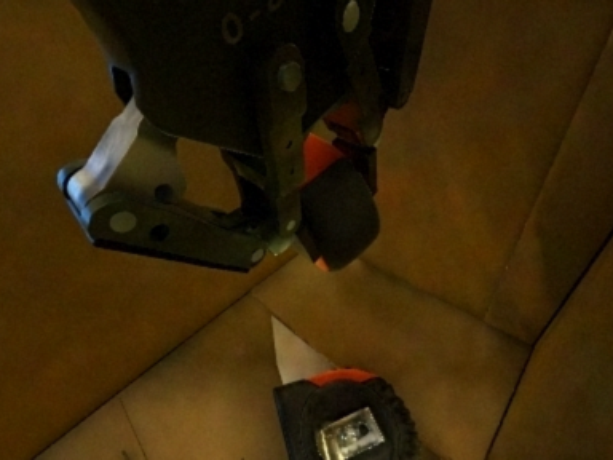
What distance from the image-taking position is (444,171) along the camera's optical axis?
179 millimetres

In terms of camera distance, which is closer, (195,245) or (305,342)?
(195,245)

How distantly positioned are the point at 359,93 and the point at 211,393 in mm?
216

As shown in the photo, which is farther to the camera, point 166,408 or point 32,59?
point 166,408

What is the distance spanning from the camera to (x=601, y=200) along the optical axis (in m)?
0.134

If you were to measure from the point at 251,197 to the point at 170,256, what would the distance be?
0.047 m

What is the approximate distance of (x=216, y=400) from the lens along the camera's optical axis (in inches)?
7.90

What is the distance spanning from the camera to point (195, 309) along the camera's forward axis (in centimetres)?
23.4

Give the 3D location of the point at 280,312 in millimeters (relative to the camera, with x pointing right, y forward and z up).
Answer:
(-24, 248, -72)

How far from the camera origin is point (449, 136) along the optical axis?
166 mm

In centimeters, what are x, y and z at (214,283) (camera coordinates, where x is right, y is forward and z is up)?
(-7.9, 23.8, -4.5)

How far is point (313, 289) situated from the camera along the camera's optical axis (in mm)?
263

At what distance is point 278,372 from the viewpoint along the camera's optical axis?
0.692 feet

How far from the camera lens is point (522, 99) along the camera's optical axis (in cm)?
13.6

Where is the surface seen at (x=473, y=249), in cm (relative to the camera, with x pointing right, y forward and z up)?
(11.2, 19.5, -1.4)

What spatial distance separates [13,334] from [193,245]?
0.511 feet

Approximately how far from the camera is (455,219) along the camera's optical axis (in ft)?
0.630

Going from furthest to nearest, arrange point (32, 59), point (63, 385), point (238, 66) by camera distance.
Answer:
point (63, 385), point (32, 59), point (238, 66)

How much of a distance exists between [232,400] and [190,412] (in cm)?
2.9

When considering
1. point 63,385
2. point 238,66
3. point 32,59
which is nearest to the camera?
point 238,66

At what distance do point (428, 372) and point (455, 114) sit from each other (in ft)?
0.539
